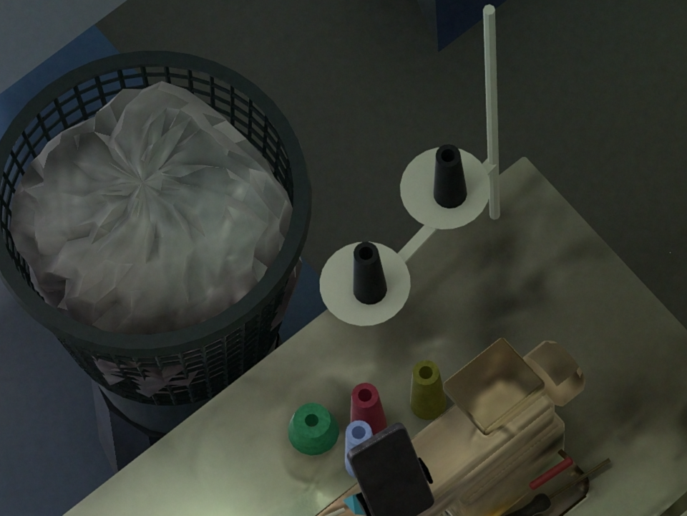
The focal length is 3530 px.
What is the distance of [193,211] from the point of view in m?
4.566

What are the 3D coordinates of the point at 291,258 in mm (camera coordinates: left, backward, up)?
(67, -4589, 0)

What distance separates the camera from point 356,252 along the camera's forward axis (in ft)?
14.370

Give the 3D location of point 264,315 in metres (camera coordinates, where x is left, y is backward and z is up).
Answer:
(0.105, -4.695, -0.077)

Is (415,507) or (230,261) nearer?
(415,507)

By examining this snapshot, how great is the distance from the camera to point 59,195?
15.102 feet

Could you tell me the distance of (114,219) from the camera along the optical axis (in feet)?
15.028

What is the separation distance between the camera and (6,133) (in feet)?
15.353

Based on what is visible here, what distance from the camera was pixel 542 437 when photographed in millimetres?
4427

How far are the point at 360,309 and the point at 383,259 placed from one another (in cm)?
7.6

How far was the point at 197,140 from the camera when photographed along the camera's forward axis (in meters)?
4.619

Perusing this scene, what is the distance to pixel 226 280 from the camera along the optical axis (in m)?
4.625

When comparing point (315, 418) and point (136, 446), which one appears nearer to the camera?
point (315, 418)

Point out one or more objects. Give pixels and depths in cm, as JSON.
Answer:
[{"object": "thread stand", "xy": [427, 206], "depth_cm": 452.6}, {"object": "dark rounded rectangular block", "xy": [391, 466], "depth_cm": 423.5}, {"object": "black thread cone", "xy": [445, 185], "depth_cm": 446.6}, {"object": "olive green thread cone", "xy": [425, 405], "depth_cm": 456.1}, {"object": "laundry basket", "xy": [128, 278], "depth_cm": 456.1}, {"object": "screwdriver", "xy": [532, 507], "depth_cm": 452.6}]

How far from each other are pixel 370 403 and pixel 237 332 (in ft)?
0.819

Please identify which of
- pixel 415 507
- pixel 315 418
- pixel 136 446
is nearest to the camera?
pixel 415 507

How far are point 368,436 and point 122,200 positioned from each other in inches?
17.75

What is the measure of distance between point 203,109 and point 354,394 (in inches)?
17.85
